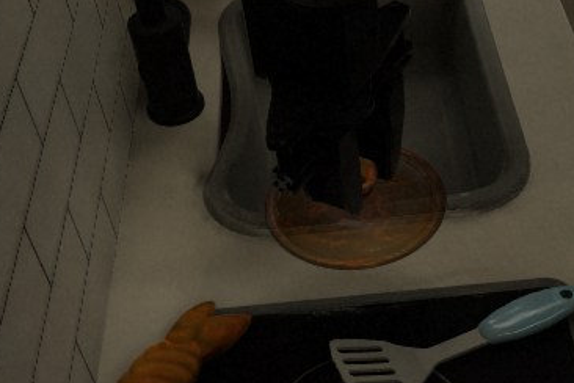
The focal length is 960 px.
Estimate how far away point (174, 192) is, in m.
0.552
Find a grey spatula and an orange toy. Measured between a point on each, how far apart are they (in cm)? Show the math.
Grey spatula: at (405, 360), depth ≈ 43.8 cm
Orange toy: at (159, 379), depth ≈ 43.8 cm
Gap in the image plane ≈ 11.3 cm
Depth gap = 43.8 - 43.8 = 0.0 cm
Straight-line distance = sqrt(gap in the image plane^2 + depth gap^2) = sqrt(11.3^2 + 0.0^2) = 11.3 cm
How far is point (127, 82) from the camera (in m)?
0.597
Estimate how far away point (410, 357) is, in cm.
44.0
